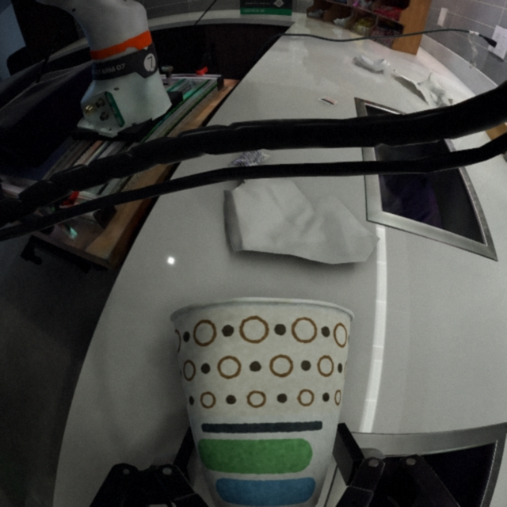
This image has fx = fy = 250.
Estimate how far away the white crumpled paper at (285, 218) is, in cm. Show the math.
Real size ≈ 12.7 cm
Endpoints: (224, 211), (365, 228)
Size in the image = √((365 − 224)² + (228 − 211)²) = 142 px
Distance = focal length × real size ÷ size in the image = 250 × 12.7 ÷ 142 = 22.4 cm
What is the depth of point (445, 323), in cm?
16.9
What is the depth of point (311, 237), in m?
0.20
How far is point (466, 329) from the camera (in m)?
0.16
